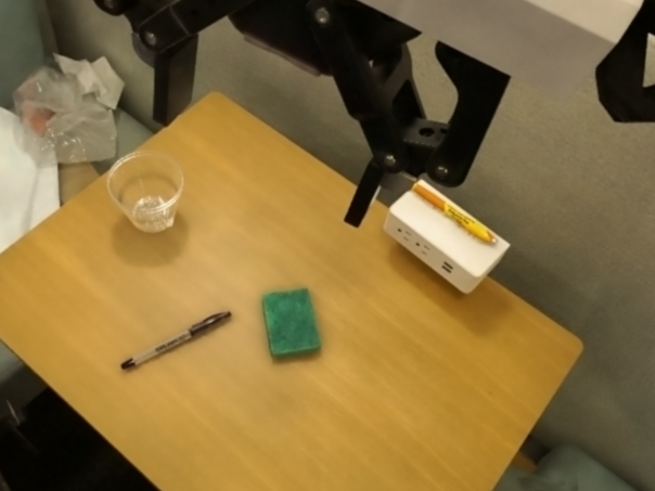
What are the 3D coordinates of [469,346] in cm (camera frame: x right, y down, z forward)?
(17.8, 12.8, 80.3)

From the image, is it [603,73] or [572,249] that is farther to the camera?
[572,249]

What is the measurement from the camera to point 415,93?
0.770 feet

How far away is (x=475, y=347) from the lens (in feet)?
2.636

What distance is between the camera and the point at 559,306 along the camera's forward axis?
946 mm

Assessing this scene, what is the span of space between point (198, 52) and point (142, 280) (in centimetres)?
49.9

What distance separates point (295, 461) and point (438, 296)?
0.287 m

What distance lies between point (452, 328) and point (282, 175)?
32.3 centimetres

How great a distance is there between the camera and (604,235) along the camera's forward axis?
0.820 meters

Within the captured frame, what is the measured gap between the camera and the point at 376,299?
82.4 centimetres

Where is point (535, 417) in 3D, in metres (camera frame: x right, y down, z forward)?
(0.248, 0.208, 0.763)

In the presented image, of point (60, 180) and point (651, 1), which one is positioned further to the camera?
point (60, 180)

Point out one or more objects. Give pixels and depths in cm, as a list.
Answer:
- clear plastic bag (79, 100): 124.8 cm
- green sponge (302, 336): 76.8 cm
- clear plastic cup (156, 222): 80.8 cm
- yellow pen (466, 222): 78.8 cm
- white power strip (435, 247): 78.0 cm

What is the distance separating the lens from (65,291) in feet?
2.560

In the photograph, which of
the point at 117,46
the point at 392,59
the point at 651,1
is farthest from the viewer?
the point at 117,46

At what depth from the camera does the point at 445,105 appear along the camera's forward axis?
33.60 inches

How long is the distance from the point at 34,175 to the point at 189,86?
1009mm

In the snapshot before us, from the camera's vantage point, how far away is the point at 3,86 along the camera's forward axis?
126.0 cm
